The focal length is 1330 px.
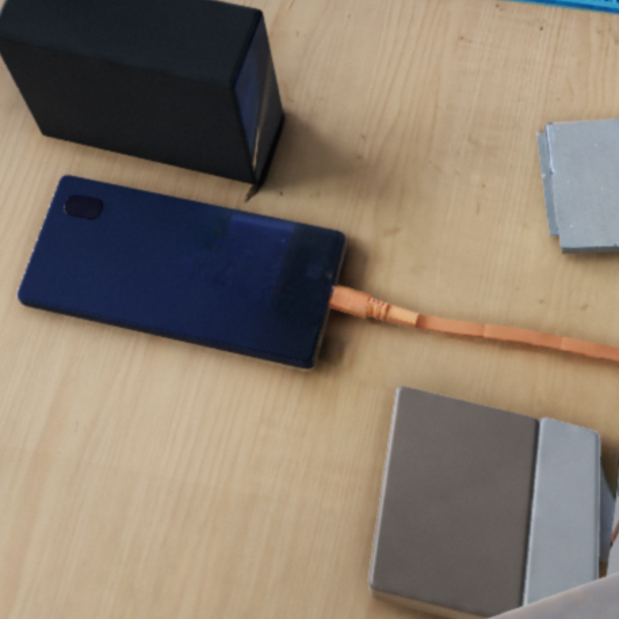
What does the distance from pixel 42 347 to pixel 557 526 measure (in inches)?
10.39

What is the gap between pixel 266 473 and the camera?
0.621m

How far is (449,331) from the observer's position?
636 mm

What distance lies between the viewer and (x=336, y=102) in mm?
701

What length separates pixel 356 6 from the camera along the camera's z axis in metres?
0.725

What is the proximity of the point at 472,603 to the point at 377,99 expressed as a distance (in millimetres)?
273

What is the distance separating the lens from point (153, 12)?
62.3 centimetres

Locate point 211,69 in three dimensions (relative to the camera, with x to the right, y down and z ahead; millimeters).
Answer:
(-44, -109, 607)

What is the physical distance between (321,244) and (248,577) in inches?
6.54

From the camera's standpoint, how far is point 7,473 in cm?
63.3

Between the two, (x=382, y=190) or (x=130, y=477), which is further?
(x=382, y=190)

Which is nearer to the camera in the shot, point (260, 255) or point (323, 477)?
point (323, 477)

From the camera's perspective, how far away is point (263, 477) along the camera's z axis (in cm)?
62.0

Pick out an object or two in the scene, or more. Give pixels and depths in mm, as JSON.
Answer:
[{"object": "dark blue phone", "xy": [156, 249], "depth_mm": 665}, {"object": "silver-grey square plate", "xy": [611, 174], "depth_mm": 660}, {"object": "grey block", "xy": [462, 542], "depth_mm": 576}, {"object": "black box", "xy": [126, 75], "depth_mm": 622}, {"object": "orange cord", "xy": [360, 306], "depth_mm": 642}]

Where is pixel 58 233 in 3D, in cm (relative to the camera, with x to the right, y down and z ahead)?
(-12.6, -3.8, 67.5)

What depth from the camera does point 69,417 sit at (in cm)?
64.2

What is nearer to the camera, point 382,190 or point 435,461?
point 435,461

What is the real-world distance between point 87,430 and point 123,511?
4.5 cm
